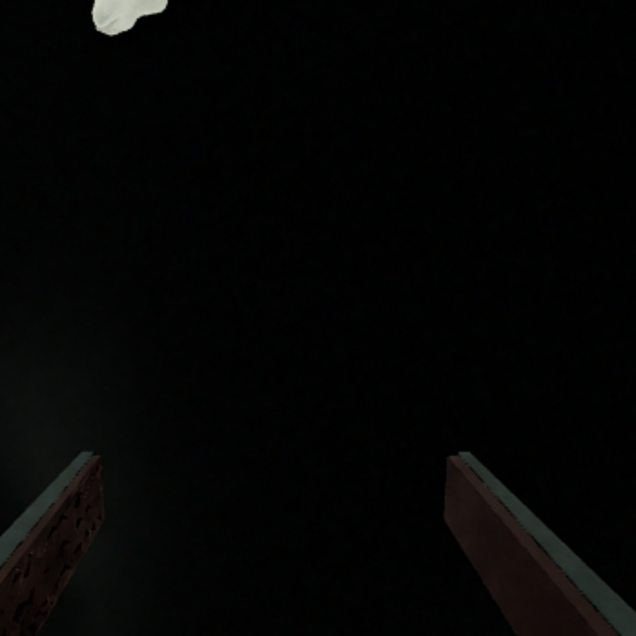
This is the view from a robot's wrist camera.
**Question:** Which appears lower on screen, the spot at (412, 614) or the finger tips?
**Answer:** In the camera image, the spot at (412, 614) appears lower than the finger tips.

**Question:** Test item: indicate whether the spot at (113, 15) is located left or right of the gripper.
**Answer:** Left, as far as I can tell.

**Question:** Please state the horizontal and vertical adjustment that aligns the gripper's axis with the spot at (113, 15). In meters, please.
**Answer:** Shift 0.064m left and 0.158m up.

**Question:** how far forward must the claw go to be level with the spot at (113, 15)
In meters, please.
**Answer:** Around 0.075m forward.

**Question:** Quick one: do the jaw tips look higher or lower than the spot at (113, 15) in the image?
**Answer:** The jaw tips are lower in the image.

